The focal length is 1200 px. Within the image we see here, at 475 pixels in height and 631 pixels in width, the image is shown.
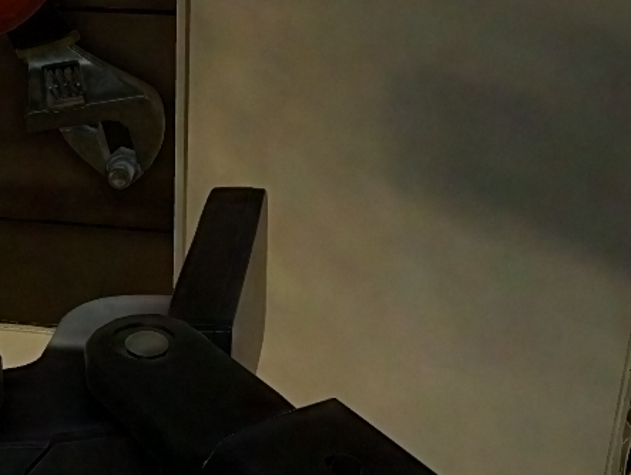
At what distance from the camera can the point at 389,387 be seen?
201mm

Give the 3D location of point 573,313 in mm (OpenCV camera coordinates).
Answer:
(36, 10, 169)

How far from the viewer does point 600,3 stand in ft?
0.498

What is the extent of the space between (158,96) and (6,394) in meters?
0.393

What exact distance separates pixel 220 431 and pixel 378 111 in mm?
94

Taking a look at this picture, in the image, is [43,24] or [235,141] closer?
[235,141]

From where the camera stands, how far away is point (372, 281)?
0.197 metres

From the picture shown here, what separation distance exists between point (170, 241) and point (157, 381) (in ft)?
1.352

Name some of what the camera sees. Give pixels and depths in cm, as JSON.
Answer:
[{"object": "adjustable wrench", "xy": [79, 127], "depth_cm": 49.5}]

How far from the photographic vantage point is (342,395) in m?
0.211

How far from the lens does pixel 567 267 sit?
0.549 feet

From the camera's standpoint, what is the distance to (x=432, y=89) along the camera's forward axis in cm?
17.6

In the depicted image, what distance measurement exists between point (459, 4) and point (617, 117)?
0.028 metres

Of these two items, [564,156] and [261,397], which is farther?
[564,156]

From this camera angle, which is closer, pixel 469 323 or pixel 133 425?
pixel 133 425

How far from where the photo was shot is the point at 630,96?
0.501 feet

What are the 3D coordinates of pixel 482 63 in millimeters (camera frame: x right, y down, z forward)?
(23, -24, 168)

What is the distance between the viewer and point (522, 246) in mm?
172
